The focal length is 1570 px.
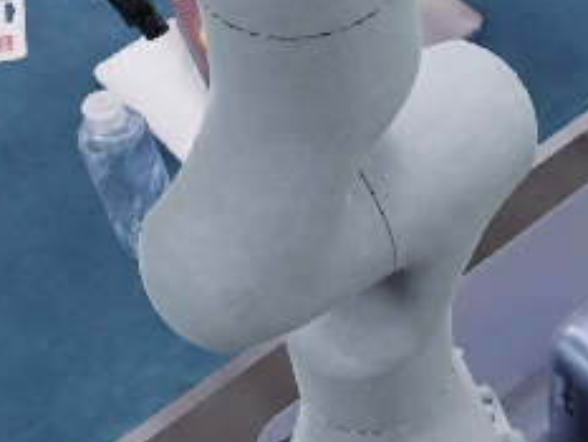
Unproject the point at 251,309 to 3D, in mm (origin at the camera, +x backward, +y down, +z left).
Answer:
(-872, 49, 23)

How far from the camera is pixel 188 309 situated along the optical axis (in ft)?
2.87

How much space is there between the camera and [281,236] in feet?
2.78

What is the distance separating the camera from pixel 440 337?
1.01m

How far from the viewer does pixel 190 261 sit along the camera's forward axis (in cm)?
86.4

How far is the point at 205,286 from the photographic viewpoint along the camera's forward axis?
0.86 m

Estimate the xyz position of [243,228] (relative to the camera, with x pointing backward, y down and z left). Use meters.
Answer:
(-0.849, 0.004, 0.027)

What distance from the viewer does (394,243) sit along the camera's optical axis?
0.90 m

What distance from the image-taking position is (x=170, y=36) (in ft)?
4.91

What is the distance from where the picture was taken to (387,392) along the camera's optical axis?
3.320ft

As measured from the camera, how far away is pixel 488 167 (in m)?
0.91

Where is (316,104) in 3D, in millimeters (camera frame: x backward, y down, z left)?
(-783, -58, -12)
